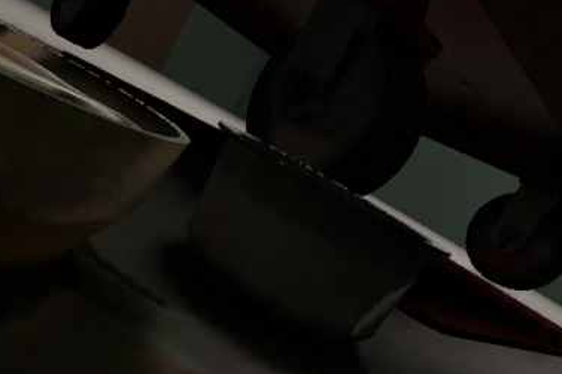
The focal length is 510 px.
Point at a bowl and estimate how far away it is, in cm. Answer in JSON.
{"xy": [337, 240], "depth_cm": 14.4}
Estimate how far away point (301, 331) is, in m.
0.156
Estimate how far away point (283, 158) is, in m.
0.214
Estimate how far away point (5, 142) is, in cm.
7.7
